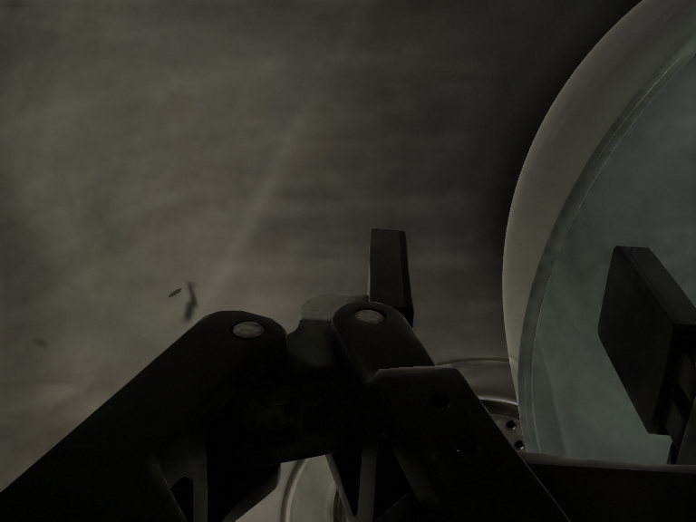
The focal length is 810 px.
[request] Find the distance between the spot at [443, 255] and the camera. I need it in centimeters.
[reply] Somewhere near 23.3 cm.
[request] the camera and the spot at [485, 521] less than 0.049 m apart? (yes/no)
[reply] No.
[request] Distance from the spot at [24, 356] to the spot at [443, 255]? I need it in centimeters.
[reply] Estimated: 12.1 cm.
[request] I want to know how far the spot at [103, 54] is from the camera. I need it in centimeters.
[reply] Looks like 19.6 cm.
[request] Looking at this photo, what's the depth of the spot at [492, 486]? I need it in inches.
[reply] The depth is 3.2 in.
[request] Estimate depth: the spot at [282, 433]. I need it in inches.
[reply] Estimated at 4.9 in.
